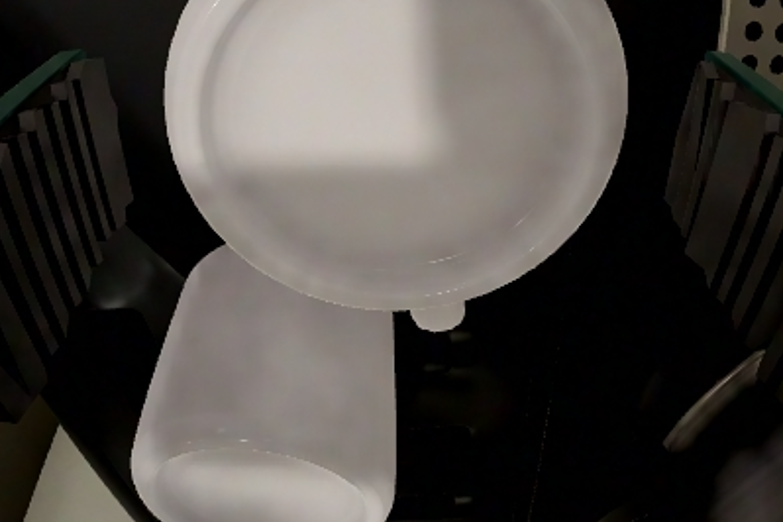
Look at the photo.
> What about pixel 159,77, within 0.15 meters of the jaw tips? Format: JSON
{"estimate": true}
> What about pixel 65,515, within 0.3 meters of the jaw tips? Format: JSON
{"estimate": false}
